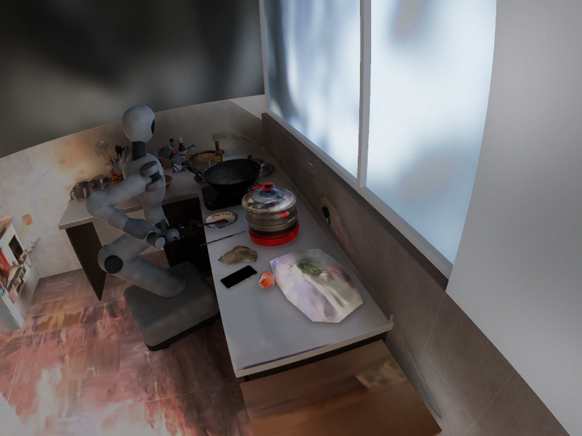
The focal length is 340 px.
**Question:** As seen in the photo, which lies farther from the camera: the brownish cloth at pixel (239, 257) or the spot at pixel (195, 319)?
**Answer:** spot at pixel (195, 319)

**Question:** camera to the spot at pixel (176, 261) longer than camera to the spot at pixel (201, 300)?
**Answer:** Yes

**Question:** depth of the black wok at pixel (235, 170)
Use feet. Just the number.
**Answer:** 7.0

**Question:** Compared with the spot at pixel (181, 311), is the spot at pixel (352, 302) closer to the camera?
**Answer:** Yes

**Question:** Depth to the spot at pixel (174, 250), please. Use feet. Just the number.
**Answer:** 7.8

